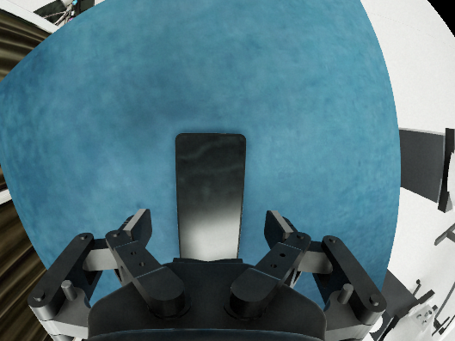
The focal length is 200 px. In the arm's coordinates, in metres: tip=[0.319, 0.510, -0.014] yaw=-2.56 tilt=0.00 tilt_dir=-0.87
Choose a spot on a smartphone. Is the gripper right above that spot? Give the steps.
Smartphone: at (202, 229)
Spot straight below the gripper: (208, 193)
Error right in the image ≈ -0.006 m
Error up in the image ≈ -0.042 m
Image right, in the arm's axes = (cos(yaw), sin(yaw)) = (cos(-2.56), sin(-2.56)) = (-0.836, -0.549)
Image up, in the arm's axes = (-sin(yaw), cos(yaw)) = (0.549, -0.836)
Move = error right × image right + error up × image up = -0.006 × (-0.836, -0.549) + (-0.042) × (0.549, -0.836) = (-0.018, 0.038) m
Goal = tip + move = (0.319, 0.510) + (-0.018, 0.038) = (0.301, 0.548) m
Length of the move = √((-0.018)² + 0.038²) = 0.042 m
Lined up (within 0.02 m)? 0.042 ≥ 0.02, so no
